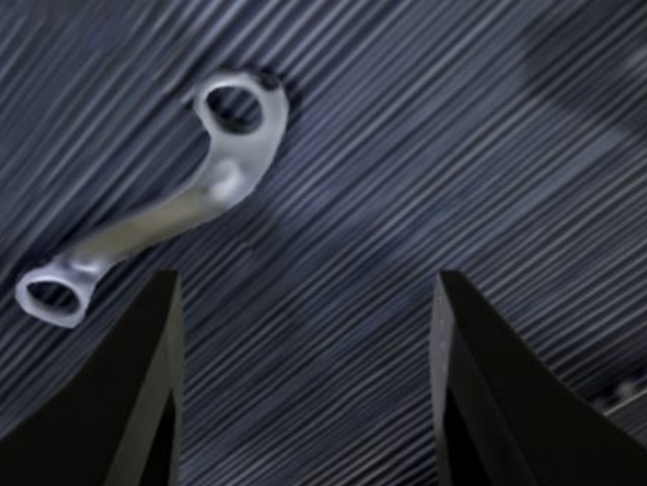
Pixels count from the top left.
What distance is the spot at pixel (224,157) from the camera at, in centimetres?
20.6 centimetres
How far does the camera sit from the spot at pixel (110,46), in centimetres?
19.3 centimetres
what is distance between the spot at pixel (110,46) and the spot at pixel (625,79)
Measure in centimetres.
8.5 centimetres
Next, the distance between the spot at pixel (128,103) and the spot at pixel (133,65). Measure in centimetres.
0.8 centimetres
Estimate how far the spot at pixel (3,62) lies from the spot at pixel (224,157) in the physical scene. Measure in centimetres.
4.1 centimetres
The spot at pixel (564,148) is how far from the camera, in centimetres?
20.8 centimetres
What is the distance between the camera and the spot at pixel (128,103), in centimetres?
20.2 centimetres
